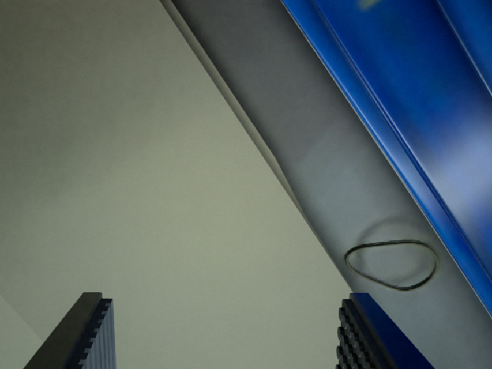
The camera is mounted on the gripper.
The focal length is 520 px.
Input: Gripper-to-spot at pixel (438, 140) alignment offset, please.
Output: right: 80 mm; up: 39 mm
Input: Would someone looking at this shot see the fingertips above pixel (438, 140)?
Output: no
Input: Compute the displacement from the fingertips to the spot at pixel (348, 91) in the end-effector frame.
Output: right: 50 mm; up: 56 mm; forward: 88 mm
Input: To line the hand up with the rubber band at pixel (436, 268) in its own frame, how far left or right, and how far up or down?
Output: right: 104 mm; down: 29 mm
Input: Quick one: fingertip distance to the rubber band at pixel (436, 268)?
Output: 157 mm
